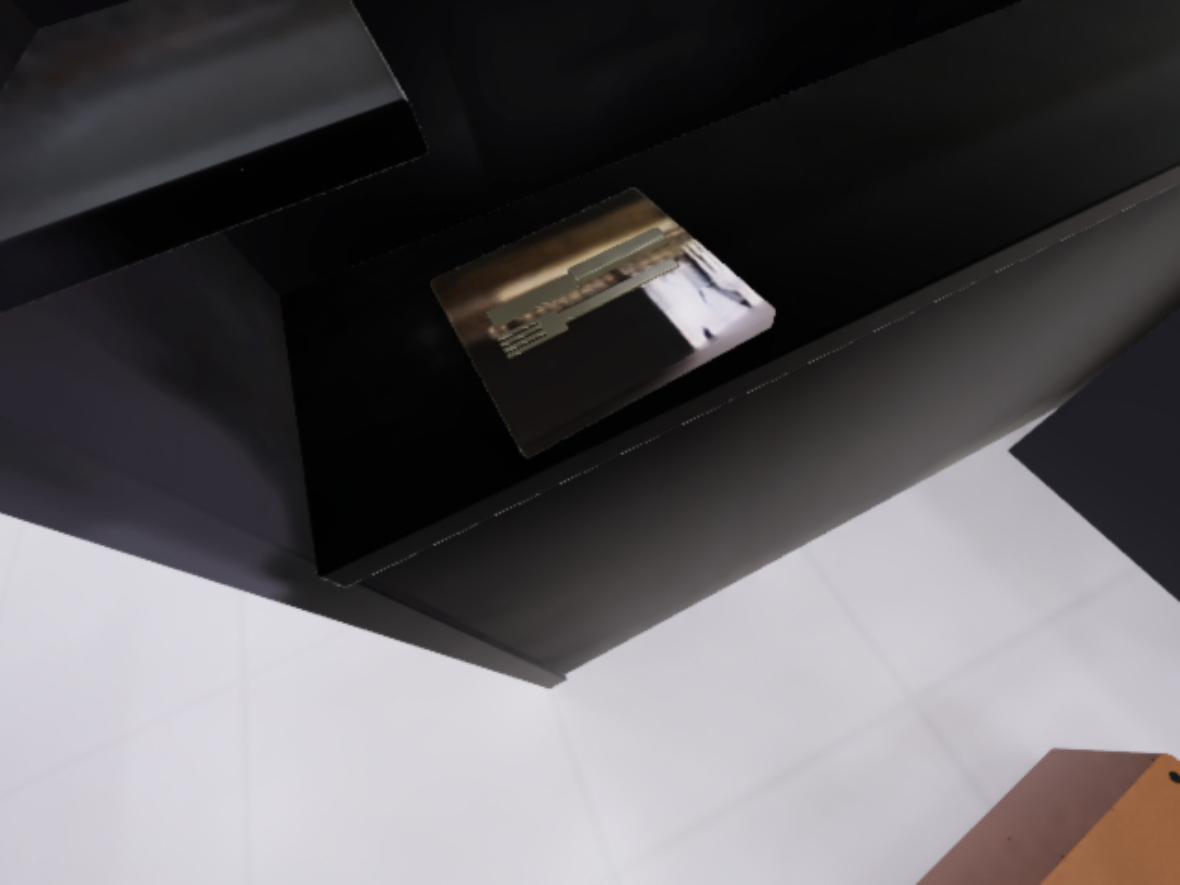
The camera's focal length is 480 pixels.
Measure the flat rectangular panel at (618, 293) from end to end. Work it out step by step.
Physical size ≈ 18.5 cm
Edges: (477, 370), (704, 247)
Apparent size = √((704 - 477)² + (370 - 247)²) = 258 px
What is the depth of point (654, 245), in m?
0.352
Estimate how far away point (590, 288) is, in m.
0.344
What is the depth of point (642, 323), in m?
0.320
